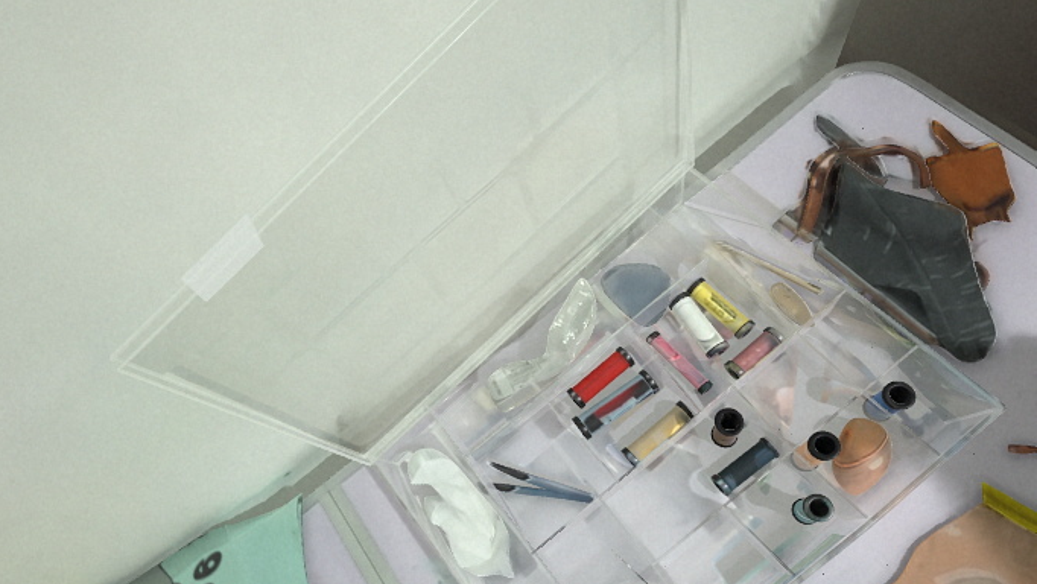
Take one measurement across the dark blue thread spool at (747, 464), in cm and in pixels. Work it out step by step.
Physical size: about 4.9 cm
Endpoints: (717, 488), (773, 445)
Apparent size = sqrt((773 - 717)^2 + (488 - 445)^2) = 71 px
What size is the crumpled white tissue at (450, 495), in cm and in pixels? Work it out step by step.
Physical size: about 11.1 cm
Endpoints: (421, 448), (500, 574)
Apparent size = sqrt((500 - 421)^2 + (574 - 448)^2) = 149 px
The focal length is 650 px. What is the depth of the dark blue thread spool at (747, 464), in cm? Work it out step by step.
Depth = focal length * physical size / apparent size = 650 * 4.9 / 71 = 44.9 cm
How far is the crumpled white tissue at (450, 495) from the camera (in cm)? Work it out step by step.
Depth = focal length * physical size / apparent size = 650 * 11.1 / 149 = 48.4 cm
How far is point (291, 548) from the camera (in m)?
0.541
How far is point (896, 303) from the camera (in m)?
0.480
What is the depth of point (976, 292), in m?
0.465
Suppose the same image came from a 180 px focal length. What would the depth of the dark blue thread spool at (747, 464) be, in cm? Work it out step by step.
Depth = focal length * physical size / apparent size = 180 * 4.9 / 71 = 12.4 cm
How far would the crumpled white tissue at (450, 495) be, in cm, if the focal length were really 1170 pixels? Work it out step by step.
Depth = focal length * physical size / apparent size = 1170 * 11.1 / 149 = 87.2 cm
